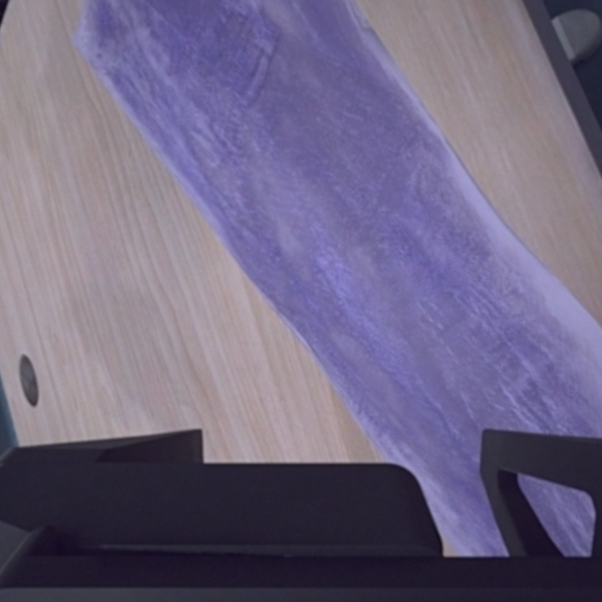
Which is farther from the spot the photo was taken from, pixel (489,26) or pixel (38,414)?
Pixel (38,414) is deeper.
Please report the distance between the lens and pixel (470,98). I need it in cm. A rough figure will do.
18 centimetres.
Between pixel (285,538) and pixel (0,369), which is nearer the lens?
It's pixel (285,538).
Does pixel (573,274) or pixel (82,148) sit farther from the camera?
Pixel (82,148).
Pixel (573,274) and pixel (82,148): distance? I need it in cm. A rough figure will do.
Roughly 32 centimetres in a straight line.
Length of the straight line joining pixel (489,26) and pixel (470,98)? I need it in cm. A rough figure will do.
About 2 centimetres apart.
